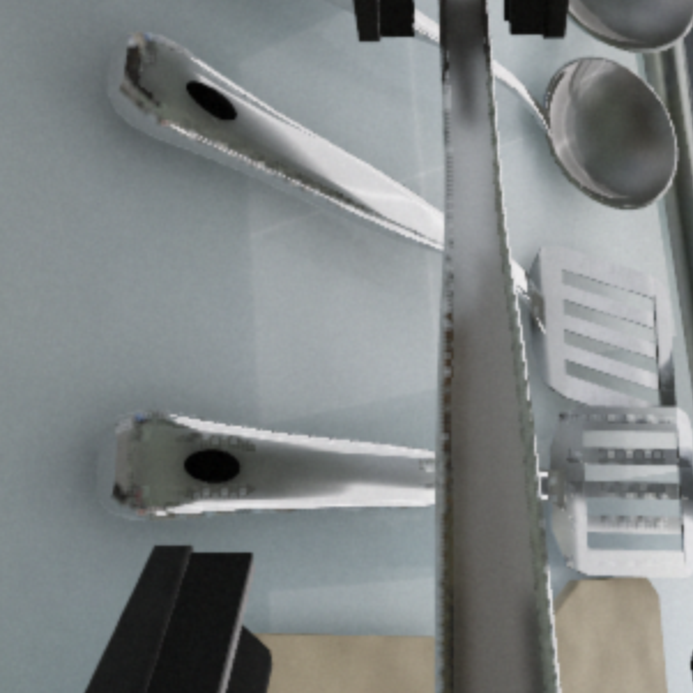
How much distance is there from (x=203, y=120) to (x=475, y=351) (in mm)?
121

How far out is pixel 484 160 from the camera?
21.0cm

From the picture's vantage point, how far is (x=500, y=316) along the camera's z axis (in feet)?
0.653

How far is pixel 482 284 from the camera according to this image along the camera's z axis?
0.201m

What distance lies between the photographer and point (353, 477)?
294mm

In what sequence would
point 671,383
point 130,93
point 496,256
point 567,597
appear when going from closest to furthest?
1. point 496,256
2. point 130,93
3. point 567,597
4. point 671,383

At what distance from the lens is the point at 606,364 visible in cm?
44.7

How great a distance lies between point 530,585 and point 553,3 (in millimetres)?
124

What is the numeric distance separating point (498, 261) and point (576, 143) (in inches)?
12.20

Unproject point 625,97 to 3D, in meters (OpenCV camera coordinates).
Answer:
(0.139, -0.125, 0.493)

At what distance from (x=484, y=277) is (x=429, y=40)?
0.199 meters

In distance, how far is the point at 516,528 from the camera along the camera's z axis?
188 mm

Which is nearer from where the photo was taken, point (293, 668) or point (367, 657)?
point (293, 668)

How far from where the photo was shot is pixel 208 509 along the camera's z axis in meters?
0.257

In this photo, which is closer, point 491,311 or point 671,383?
point 491,311

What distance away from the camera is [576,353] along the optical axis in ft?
1.434

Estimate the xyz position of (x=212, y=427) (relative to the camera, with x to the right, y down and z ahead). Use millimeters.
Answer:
(-33, 20, 261)
